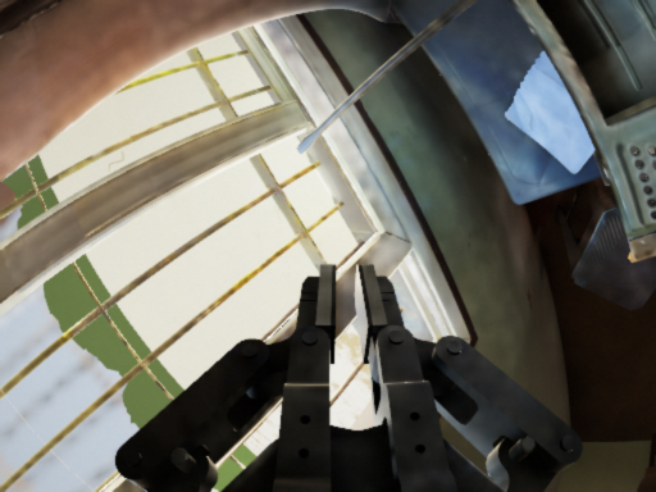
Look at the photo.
estimated depth of the long screwdriver at pixel column 428, row 31 = 4.4in
real distance the spot at column 583, row 64 to the long screwdriver at pixel column 428, row 31 = 2.8in
farther item, the spot at column 429, row 44 vs the spot at column 231, row 402 = the spot at column 429, row 44
